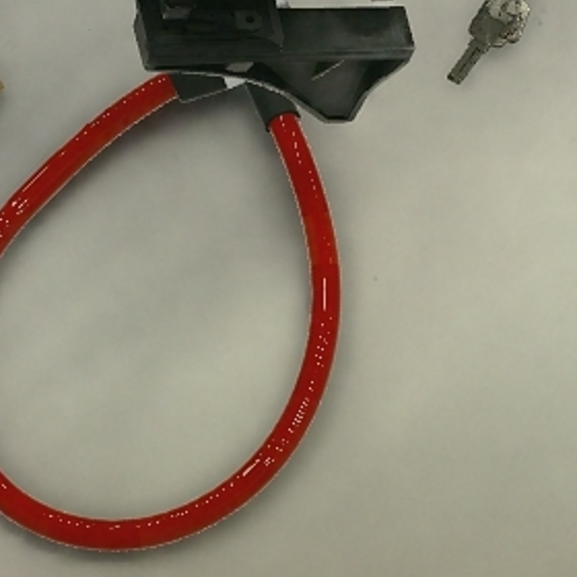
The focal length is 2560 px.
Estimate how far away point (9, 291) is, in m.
1.104
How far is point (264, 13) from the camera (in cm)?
92.2
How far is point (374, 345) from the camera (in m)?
1.069
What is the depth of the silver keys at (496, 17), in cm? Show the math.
Real span ≈ 2.2 cm
Endpoints: (478, 8), (522, 31)
Span in pixels = √((522 - 478)² + (31 - 8)²) = 50 px
Depth = focal length · real span / span in pixels = 2560 · 2.2 / 50 = 112.6 cm
